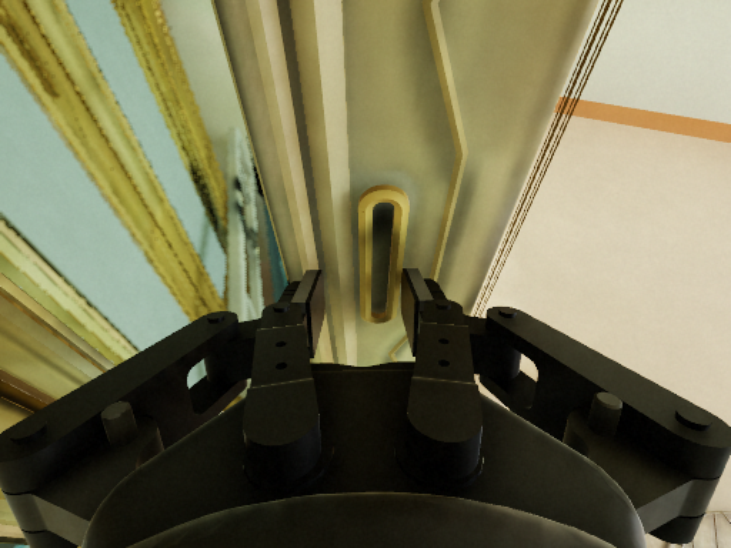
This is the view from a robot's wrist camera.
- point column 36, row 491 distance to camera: 6 cm
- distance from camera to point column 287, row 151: 11 cm
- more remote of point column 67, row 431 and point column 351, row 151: Point column 351, row 151
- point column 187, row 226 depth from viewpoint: 12 cm
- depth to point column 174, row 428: 9 cm
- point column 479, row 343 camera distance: 11 cm
